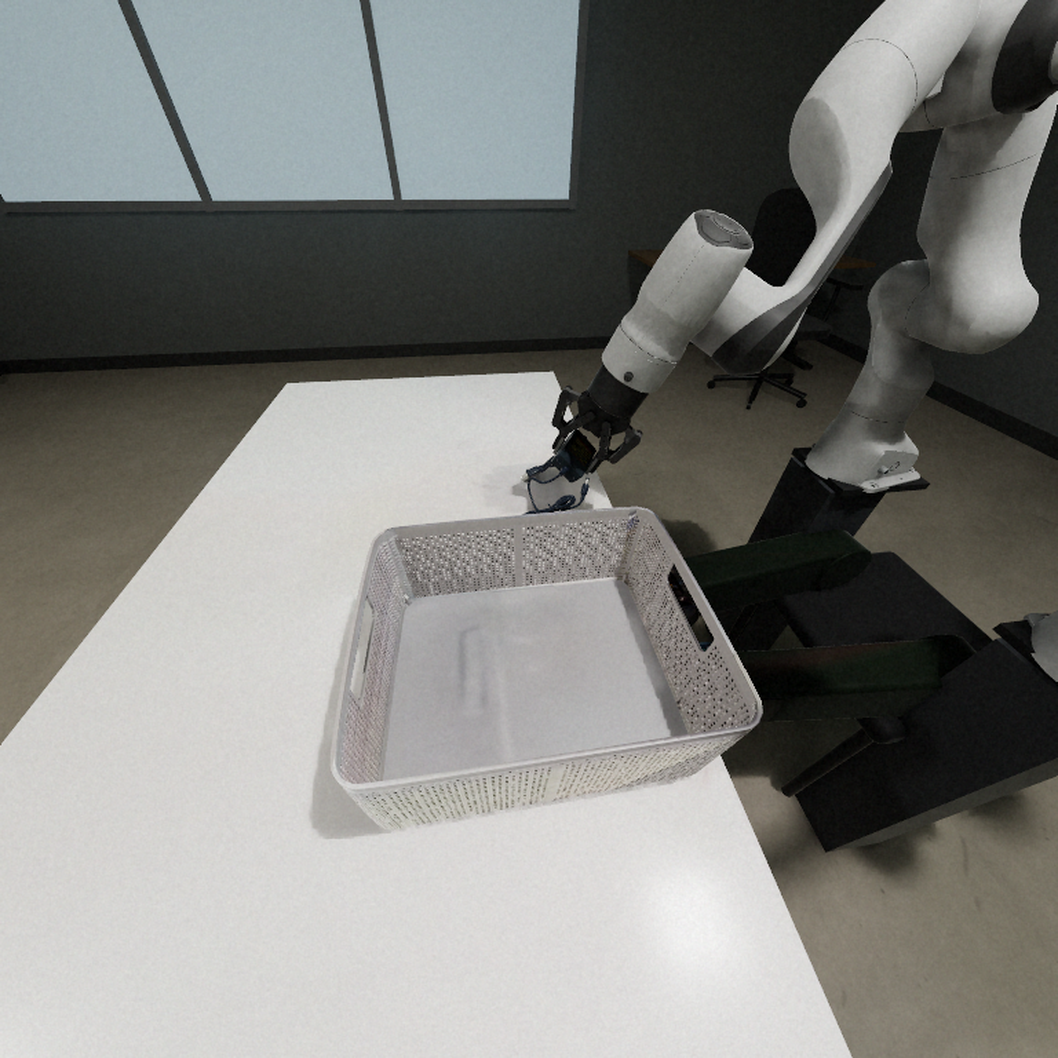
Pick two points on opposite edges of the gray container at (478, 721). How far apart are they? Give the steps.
Real size ~ 30.8 cm
Edges: (506, 516), (557, 800)
Size in the image = sqrt((557 - 506)**2 + (800 - 516)**2) = 289 px
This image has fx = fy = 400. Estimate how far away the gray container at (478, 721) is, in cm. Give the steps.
Distance from the camera = focal length * real size / size in the image = 400 * 30.8 / 289 = 42.6 cm
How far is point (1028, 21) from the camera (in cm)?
40.6
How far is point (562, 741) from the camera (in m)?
0.432
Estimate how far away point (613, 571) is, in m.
0.594
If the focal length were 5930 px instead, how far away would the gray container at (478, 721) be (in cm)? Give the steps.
Distance from the camera = focal length * real size / size in the image = 5930 * 30.8 / 289 = 632.0 cm
